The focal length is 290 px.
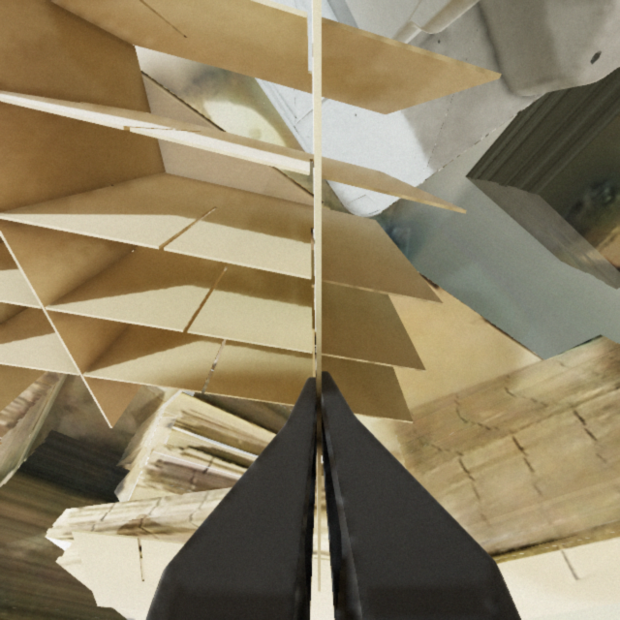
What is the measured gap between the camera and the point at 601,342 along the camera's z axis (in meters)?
0.42

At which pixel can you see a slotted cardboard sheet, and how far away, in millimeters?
(316, 130), 58 millimeters

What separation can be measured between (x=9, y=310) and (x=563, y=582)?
0.62m

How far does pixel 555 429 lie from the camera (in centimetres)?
38.2

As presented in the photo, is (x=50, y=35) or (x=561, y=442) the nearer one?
(x=50, y=35)

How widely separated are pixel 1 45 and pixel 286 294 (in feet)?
0.68

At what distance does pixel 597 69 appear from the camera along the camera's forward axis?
0.31m

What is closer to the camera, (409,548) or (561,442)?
(409,548)

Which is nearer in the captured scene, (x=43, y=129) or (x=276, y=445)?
(x=276, y=445)

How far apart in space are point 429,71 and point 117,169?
0.23m

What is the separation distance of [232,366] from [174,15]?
21.0 centimetres

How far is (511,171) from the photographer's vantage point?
54.8cm

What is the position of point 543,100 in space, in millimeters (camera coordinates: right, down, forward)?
(463, -415, 568)

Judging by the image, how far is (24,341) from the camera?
0.678ft

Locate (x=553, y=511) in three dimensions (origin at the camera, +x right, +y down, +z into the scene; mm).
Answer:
(275, 228, 323)

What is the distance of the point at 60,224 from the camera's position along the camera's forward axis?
14.6 cm

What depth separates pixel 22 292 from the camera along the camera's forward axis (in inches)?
6.84

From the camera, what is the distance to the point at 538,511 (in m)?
0.33
